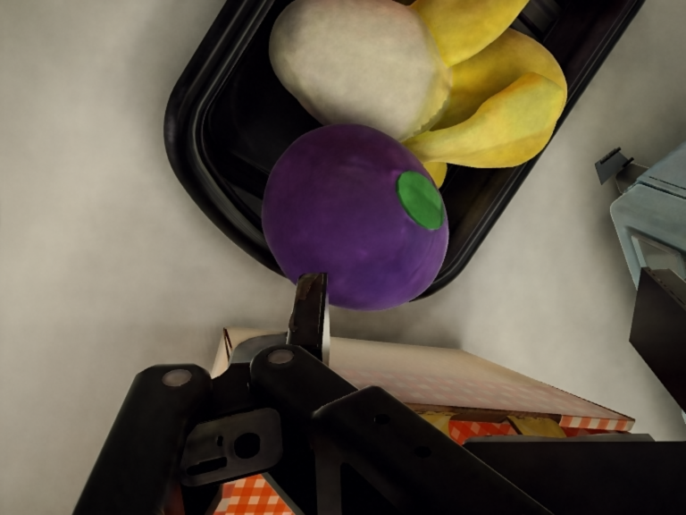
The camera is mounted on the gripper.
Q: i need the depth for pixel <317, 193>
a. 41.9 centimetres b. 20.7 centimetres
A: b
Q: is the purple fruit located at <361, 222> further away than 38 centimetres from cam
a. No b. Yes
A: a
Q: Estimate the real-world distance between the purple fruit located at <361, 222> and pixel <611, 243>.
a. 33.6 centimetres b. 50.8 centimetres c. 22.3 centimetres d. 14.8 centimetres
A: c
